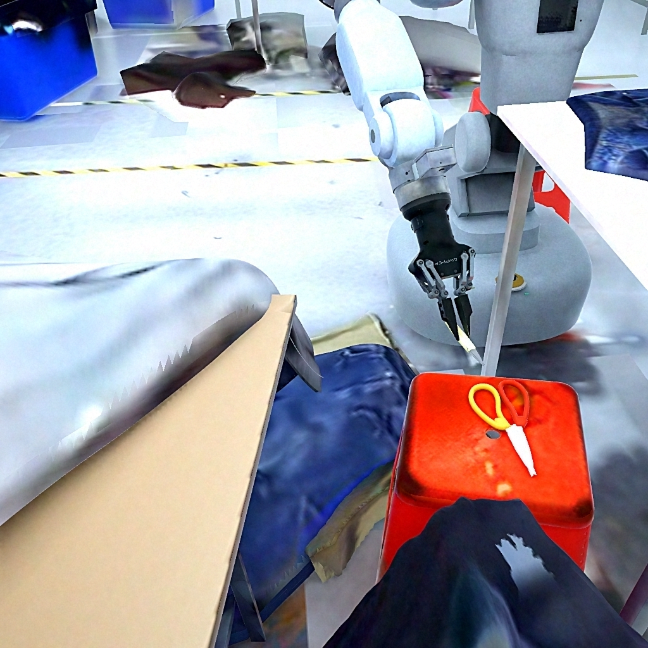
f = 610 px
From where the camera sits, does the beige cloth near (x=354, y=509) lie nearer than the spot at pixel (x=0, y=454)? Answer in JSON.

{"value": false}

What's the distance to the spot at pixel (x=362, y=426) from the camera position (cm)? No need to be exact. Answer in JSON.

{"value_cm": 139}

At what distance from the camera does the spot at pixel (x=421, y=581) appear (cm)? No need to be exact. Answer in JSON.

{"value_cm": 73}

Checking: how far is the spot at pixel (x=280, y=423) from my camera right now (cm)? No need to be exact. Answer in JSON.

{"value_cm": 136}

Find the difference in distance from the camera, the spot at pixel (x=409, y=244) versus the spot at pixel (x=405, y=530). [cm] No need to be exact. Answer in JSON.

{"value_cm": 85}

